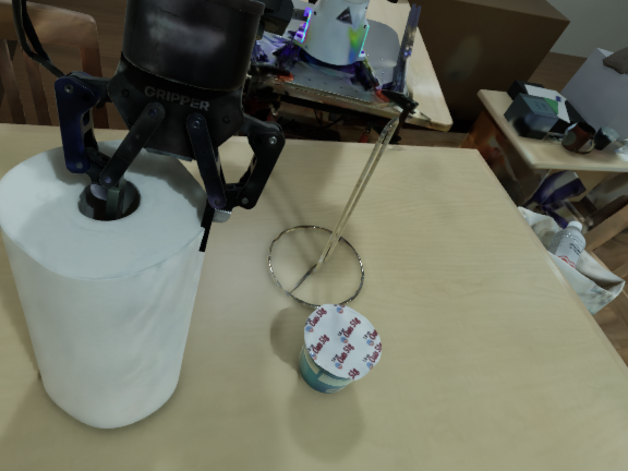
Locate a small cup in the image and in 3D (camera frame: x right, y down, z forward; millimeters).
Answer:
(336, 350), at (25, 134, 501)

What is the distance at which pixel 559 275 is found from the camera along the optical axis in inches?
32.25

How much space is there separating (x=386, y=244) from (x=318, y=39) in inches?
22.09

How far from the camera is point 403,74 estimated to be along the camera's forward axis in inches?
44.48

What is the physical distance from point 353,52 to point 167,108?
2.924 feet

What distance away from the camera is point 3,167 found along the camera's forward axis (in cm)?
62.5

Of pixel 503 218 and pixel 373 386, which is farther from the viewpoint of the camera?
pixel 503 218

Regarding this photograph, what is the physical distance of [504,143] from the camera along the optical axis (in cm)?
198.7

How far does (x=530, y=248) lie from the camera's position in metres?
0.846

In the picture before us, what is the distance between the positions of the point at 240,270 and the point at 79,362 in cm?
31.1

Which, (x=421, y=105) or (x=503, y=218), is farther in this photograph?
(x=421, y=105)

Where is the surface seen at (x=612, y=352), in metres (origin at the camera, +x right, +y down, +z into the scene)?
(0.488, 0.192, 0.732)

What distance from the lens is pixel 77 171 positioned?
26.8cm

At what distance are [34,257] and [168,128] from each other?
11.2cm

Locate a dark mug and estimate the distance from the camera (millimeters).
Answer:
(580, 134), 1756 millimeters

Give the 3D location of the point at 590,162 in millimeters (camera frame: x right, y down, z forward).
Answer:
(1119, -295, 1806)

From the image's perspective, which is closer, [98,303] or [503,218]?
[98,303]

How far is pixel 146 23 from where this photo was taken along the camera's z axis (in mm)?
218

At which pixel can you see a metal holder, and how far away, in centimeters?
(394, 120), 46.4 centimeters

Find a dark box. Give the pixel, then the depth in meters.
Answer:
(522,116), 1.766 meters

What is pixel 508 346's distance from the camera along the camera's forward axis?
680mm
